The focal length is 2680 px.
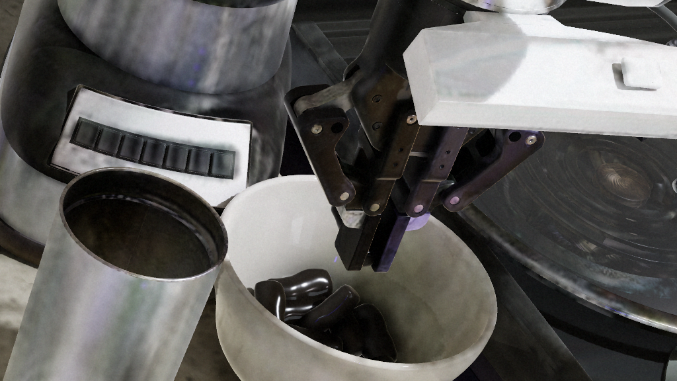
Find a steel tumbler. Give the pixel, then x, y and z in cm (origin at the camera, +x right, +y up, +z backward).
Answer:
(153, 243), at (-8.8, -2.5, -126.5)

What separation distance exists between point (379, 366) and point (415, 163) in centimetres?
13.1

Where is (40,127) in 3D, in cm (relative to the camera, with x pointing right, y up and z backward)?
(-16.0, 3.4, -144.0)

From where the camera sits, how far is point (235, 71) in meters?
1.472

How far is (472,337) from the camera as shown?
1443 mm

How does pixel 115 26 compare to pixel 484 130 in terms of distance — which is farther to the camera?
pixel 115 26

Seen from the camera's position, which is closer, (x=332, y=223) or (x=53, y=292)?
(x=53, y=292)

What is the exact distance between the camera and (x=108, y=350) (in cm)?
120.9

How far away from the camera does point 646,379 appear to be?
4.890ft

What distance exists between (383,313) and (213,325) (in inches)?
3.82

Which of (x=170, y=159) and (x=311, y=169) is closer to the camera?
(x=170, y=159)

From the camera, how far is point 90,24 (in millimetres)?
1465

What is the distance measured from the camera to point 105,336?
1.204 m

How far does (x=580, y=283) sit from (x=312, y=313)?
150mm

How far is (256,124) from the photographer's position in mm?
1481

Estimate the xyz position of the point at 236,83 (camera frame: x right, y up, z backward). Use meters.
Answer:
(-0.056, 0.059, -1.478)

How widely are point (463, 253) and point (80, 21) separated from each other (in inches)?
9.69

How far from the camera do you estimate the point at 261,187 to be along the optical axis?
145.6 cm
